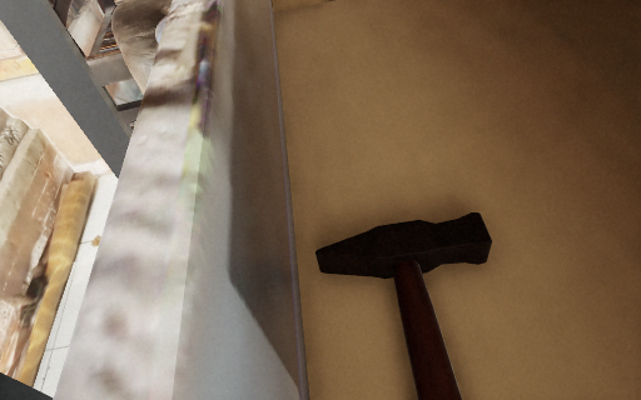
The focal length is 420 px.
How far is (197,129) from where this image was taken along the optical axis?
89 mm

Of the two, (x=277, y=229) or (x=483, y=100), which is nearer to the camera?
(x=277, y=229)

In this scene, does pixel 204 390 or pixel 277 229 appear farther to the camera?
pixel 277 229

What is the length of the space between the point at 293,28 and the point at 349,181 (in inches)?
7.72

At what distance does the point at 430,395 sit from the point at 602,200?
0.434 feet

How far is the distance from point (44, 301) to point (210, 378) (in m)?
1.128

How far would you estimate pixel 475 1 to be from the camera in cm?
34.8

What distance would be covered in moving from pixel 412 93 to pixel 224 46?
0.593 ft

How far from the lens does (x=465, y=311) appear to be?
17.6 cm

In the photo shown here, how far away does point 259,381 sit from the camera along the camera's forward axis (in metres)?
0.094

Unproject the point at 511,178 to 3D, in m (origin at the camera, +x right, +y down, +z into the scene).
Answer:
(0.100, -0.011, 0.219)

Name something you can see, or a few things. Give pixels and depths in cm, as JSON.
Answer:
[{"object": "hammer", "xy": [373, 256], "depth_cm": 17.9}]

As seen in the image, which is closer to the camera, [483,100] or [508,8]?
[483,100]

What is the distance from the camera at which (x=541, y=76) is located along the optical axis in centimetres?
27.0

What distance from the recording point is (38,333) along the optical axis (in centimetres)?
94.2

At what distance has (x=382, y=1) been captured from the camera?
37.3 cm

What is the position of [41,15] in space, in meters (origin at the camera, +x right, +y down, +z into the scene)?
(-0.373, -0.248, 0.563)

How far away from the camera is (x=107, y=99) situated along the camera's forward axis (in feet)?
2.284
